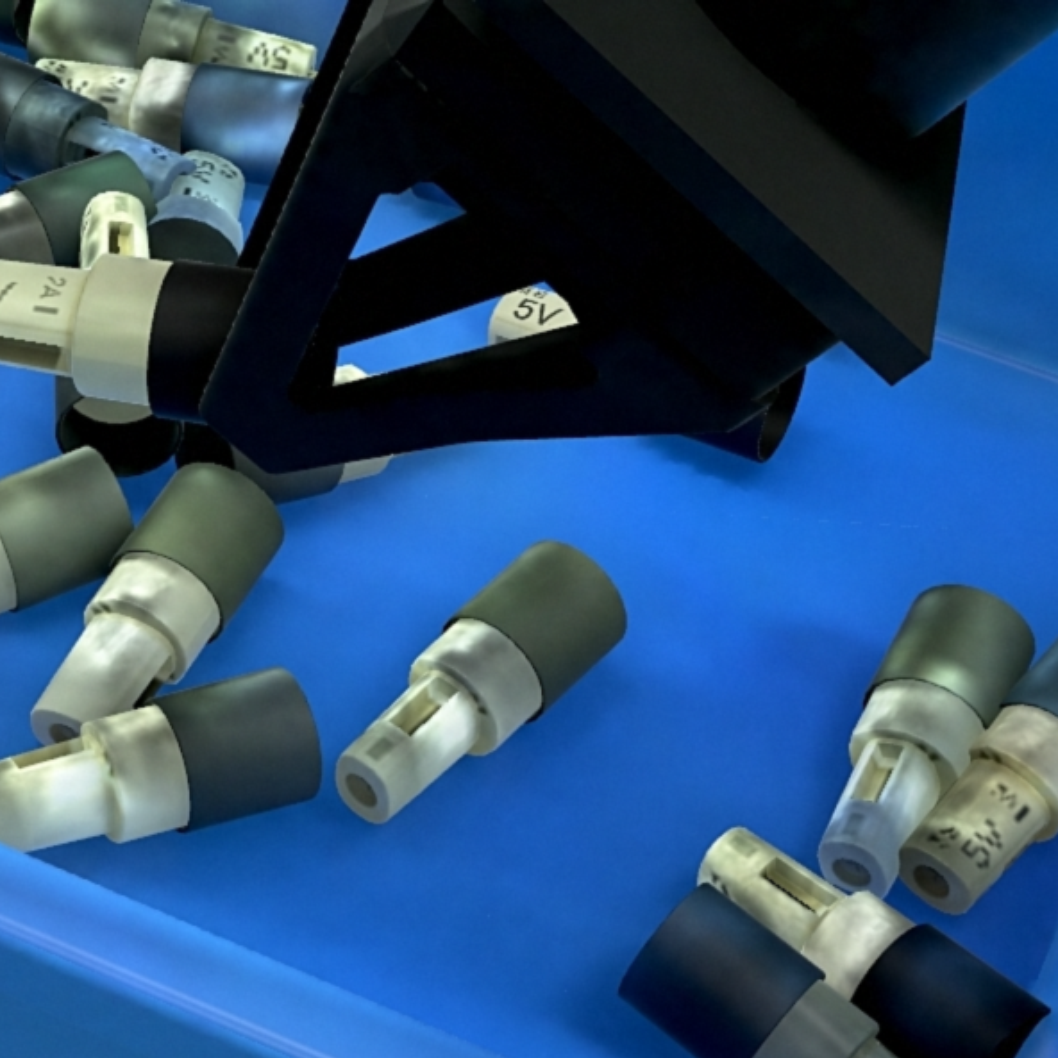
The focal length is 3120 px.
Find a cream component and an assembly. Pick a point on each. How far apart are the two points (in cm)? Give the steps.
Cream component: at (108, 333), depth: about 42.6 cm
Assembly: at (467, 688), depth: about 50.2 cm
Difference in the image plane: about 7.3 cm
Depth difference = 50.2 - 42.6 = 7.6 cm
Distance = sqrt(difference in the image plane^2 + depth difference^2) = sqrt(7.3^2 + 7.6^2) = 10.5 cm
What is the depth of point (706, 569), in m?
0.551
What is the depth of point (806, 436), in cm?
57.8
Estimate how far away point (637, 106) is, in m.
0.334
